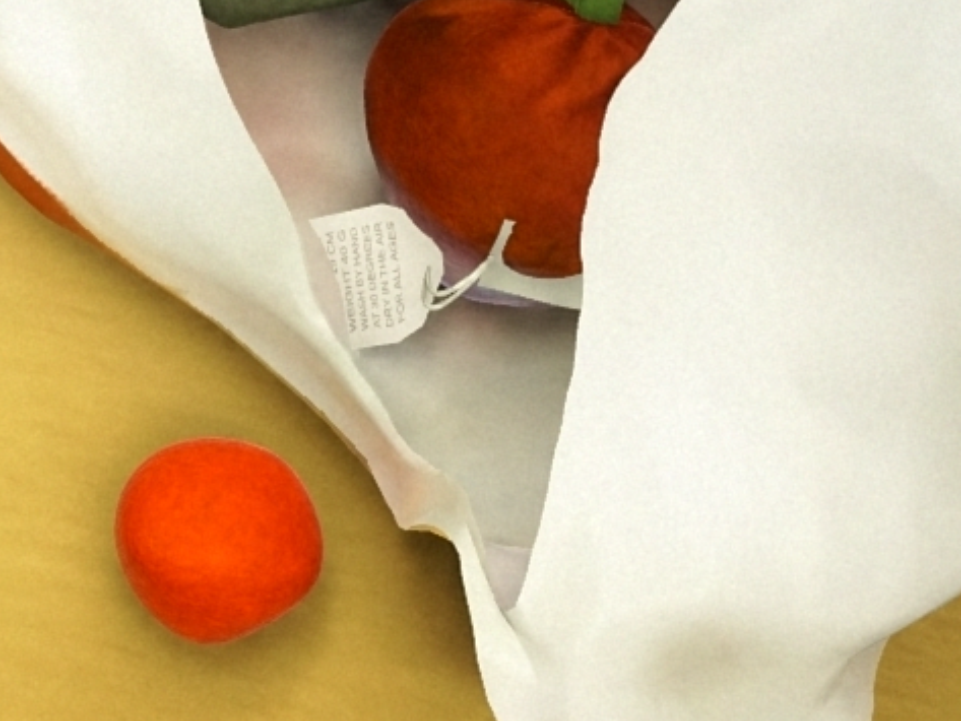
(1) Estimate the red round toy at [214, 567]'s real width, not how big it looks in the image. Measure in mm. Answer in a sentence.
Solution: The physical width of the red round toy at [214, 567] comes out to 43 mm.
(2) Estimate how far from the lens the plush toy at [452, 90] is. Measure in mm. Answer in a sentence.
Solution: The distance between the lens and the plush toy at [452, 90] is 753 mm.
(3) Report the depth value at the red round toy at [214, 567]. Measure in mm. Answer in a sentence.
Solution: The range from the camera to the red round toy at [214, 567] is 736 mm.
